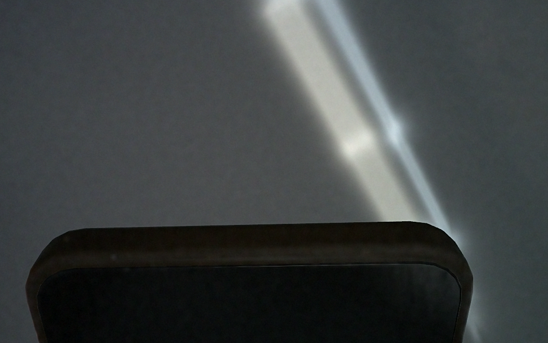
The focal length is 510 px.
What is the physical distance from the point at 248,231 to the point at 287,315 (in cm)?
1.6

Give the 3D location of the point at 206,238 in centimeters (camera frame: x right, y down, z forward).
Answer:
(-1.1, 1.1, 8.4)

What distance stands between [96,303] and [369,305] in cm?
4.6

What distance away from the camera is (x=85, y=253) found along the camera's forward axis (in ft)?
0.267

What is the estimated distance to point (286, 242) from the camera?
8.3 cm

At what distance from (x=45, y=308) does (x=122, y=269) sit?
0.054ft

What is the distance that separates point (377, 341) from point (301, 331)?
1.4 centimetres

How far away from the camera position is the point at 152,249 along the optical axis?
0.269 feet

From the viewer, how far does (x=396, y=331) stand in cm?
8.9

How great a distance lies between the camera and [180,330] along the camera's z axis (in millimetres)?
88

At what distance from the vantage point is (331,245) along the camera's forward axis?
83mm

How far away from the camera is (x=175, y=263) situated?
8.2cm

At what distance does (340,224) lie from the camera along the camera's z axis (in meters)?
0.088

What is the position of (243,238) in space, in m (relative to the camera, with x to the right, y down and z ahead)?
(-0.005, 0.011, 0.084)

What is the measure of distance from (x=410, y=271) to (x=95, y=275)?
5.1cm

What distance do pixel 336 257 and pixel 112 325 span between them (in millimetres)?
41

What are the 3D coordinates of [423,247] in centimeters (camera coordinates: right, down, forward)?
(2.4, 1.2, 8.3)

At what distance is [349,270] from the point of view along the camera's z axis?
83mm
